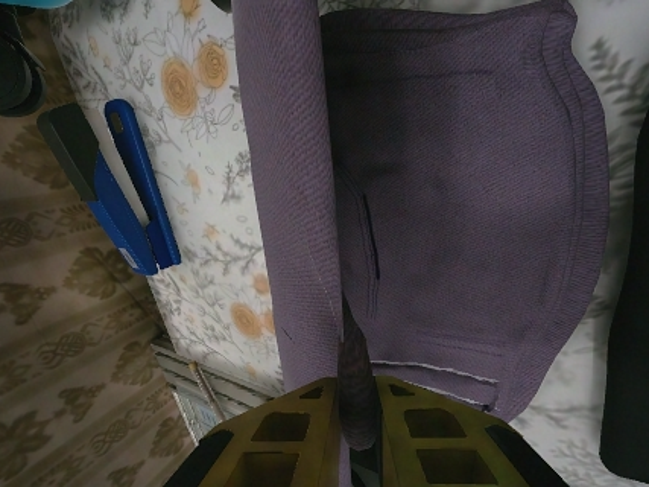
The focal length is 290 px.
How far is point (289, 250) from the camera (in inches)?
3.83

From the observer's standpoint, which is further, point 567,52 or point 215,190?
point 215,190

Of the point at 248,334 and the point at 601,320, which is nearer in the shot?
the point at 601,320

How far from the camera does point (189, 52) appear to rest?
7.98 inches

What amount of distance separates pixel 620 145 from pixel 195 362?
0.421 m

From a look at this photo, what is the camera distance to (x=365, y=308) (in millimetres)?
188

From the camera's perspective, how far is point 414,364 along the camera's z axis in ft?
0.607

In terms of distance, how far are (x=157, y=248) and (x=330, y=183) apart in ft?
0.879

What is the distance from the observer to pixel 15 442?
12.92 inches

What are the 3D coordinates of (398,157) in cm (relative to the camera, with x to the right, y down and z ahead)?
(3.8, -4.3, 14.3)

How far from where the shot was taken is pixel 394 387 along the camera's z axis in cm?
7.7

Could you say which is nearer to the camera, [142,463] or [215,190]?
[215,190]

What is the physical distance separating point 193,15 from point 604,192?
0.803 ft

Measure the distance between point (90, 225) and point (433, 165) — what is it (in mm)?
414

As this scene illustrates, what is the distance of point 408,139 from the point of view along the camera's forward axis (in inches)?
5.41

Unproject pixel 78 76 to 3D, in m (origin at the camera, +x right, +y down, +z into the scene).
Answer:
(-0.229, -0.156, 0.284)

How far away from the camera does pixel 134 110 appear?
0.257 metres

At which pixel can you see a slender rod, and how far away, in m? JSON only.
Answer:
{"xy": [208, 391], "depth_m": 0.368}
